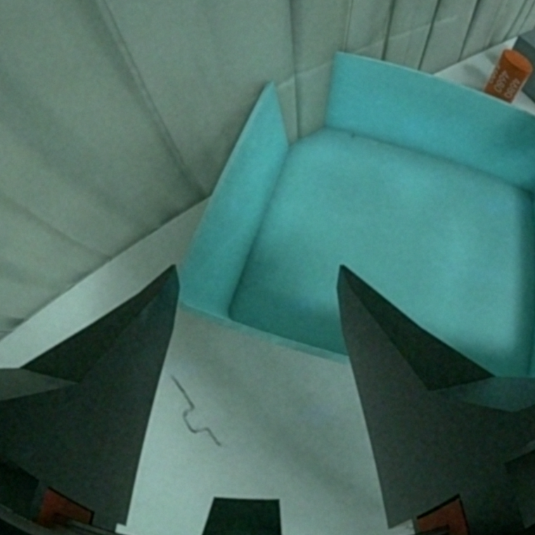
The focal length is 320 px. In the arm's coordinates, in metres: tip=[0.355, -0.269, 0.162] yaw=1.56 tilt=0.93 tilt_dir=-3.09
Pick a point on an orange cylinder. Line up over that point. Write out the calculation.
Orange cylinder: pixel (509, 72)
Spot straight below the gripper: (278, 330)
Offset right in the picture ≈ 0.299 m
Offset up in the picture ≈ 0.270 m
Picture right, in the arm's axes = (cos(yaw), sin(yaw)) = (cos(1.56), sin(1.56)) = (0.011, 1.000)
Picture up, in the arm's axes = (-sin(yaw), cos(yaw)) = (-1.000, 0.011)
Move = offset right × picture right + offset up × picture up = 0.299 × (0.011, 1.000) + 0.270 × (-1.000, 0.011) = (-0.267, 0.302) m
Goal = tip + move = (0.355, -0.269) + (-0.267, 0.302) = (0.088, 0.033) m
Distance to move = √((-0.267)² + 0.302²) = 0.403 m
Lined up before the move (within 0.02 m)? 0.403 ≥ 0.02, so no
